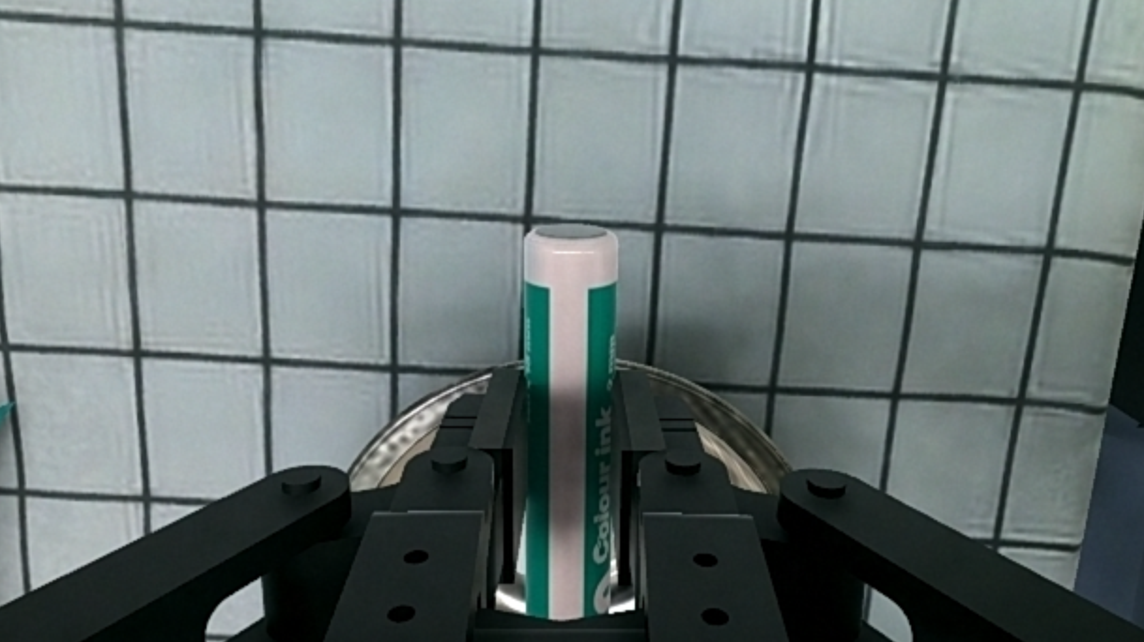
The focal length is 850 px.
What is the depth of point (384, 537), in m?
0.09
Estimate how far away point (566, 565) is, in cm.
15.2
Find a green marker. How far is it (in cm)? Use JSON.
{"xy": [568, 391], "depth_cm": 14.5}
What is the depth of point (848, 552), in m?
0.10
